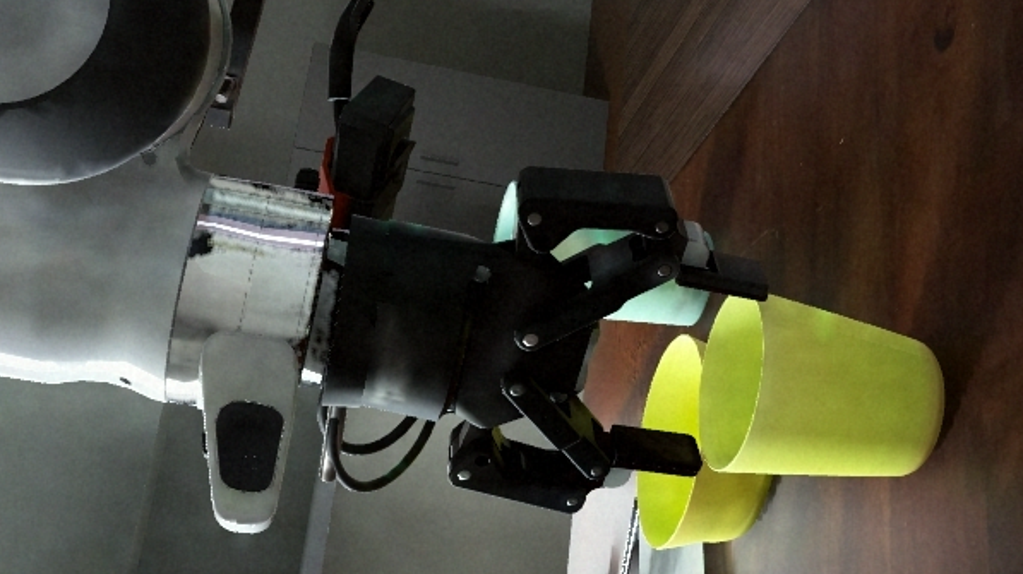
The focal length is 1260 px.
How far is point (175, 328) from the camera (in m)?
0.439
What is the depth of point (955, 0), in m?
0.570
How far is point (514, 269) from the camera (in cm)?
47.5
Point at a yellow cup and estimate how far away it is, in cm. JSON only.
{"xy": [768, 415], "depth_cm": 48.4}
